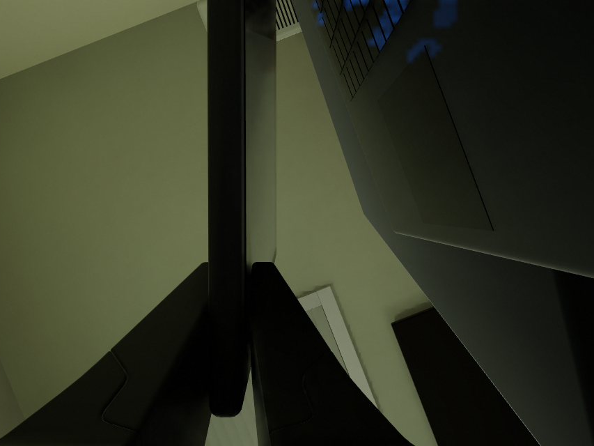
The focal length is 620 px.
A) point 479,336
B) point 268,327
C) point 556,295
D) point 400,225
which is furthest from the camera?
point 400,225

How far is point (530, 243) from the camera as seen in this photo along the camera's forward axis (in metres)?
0.186

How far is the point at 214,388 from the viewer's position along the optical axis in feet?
0.328

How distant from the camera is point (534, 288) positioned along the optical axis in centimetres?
24.5

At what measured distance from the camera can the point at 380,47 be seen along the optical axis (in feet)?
0.895

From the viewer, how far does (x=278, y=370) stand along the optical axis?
3.34 inches

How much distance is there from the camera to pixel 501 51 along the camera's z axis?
156mm

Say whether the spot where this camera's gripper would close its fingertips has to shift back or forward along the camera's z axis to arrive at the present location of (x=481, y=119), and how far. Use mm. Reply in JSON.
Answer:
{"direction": "forward", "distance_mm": 63}

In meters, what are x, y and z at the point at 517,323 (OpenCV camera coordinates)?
(0.101, 0.046, 0.284)

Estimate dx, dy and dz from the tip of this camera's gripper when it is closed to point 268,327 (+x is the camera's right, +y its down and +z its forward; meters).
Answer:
(0.008, 0.004, -0.028)

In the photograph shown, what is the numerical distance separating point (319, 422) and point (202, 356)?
0.105 feet

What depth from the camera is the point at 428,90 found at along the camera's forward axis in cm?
22.8

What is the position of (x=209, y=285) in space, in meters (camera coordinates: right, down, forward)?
(-0.014, 0.010, 0.101)

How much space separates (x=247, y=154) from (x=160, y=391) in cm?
4.7

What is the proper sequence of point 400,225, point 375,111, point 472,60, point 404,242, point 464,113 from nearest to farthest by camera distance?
point 472,60
point 464,113
point 375,111
point 400,225
point 404,242

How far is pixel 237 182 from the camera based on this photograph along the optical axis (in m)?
0.100

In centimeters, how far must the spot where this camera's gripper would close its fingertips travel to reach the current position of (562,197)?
8.5

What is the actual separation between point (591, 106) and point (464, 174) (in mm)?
98

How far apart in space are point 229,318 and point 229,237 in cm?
1.3

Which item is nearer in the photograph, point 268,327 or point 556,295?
point 268,327

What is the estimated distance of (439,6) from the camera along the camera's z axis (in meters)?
0.186

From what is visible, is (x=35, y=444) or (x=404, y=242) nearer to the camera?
(x=35, y=444)

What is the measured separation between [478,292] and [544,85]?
0.207 meters

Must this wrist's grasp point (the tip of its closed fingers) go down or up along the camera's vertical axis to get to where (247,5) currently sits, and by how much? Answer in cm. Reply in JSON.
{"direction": "up", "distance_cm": 5.2}

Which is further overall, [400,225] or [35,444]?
[400,225]

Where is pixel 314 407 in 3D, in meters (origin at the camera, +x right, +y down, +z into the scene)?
(0.002, 0.023, 0.077)

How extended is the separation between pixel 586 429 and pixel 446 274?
157mm
